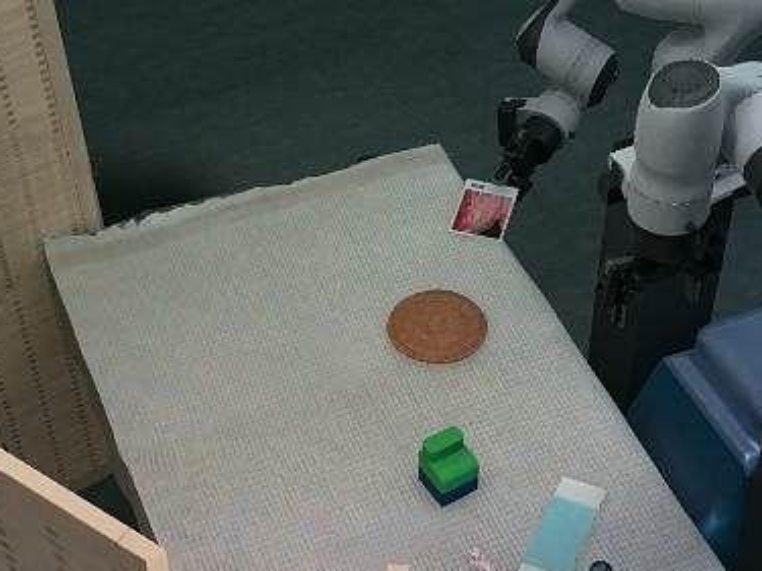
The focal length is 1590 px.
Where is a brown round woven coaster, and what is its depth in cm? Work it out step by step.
Pixel: (425, 326)
Edge pixels: (386, 326), (487, 326)
Apparent span = 487 - 386 = 101 px
Actual span: about 16.0 cm
Depth = focal length * actual span / apparent span = 1590 * 16.0 / 101 = 251.9 cm
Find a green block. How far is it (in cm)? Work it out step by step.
Pixel: (452, 462)
Edge pixels: (433, 434), (459, 485)
Apparent span = sqrt((459 - 433)^2 + (485 - 434)^2) = 57 px
Actual span: about 8.1 cm
Depth = focal length * actual span / apparent span = 1590 * 8.1 / 57 = 225.9 cm
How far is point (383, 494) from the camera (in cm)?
232.2
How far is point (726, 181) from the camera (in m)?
2.408
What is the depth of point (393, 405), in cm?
243.5
